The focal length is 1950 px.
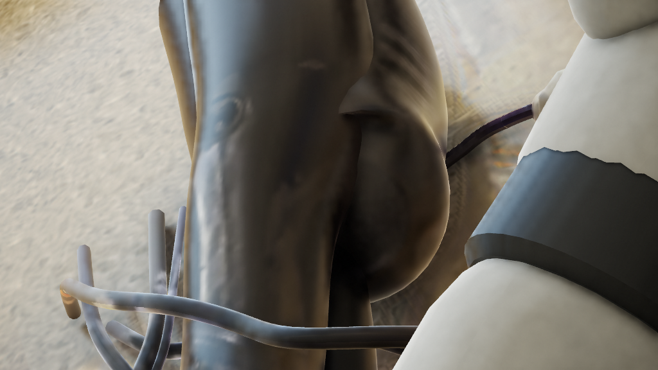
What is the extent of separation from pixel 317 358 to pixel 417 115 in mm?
138

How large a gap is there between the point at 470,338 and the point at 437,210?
1.329 feet

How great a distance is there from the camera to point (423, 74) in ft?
2.617

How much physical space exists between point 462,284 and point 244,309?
29.9cm

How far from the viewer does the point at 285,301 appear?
66.0cm

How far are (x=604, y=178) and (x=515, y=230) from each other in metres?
0.019

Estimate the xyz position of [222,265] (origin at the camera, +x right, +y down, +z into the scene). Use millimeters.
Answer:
(-37, 28, 673)

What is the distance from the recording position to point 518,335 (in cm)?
34.1

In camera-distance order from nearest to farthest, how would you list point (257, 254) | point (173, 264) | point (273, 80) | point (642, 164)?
point (642, 164) → point (257, 254) → point (273, 80) → point (173, 264)

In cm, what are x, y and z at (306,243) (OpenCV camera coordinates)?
(-0.8, 2.0, 68.8)

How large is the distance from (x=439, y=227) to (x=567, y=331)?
41.4 cm

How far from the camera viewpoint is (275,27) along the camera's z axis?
75.8 centimetres

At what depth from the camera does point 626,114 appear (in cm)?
35.4

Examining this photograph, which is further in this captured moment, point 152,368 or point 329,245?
point 152,368

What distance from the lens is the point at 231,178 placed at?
70.3cm

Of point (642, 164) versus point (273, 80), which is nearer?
point (642, 164)

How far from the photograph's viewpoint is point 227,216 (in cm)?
69.0

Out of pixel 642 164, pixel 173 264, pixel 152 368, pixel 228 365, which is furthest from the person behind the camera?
pixel 173 264

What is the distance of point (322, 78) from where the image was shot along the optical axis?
74.0cm

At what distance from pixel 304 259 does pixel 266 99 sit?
0.247ft

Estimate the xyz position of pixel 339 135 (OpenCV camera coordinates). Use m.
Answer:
(0.004, -0.019, 0.731)

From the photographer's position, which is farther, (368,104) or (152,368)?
(152,368)

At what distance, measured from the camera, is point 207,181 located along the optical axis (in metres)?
0.711
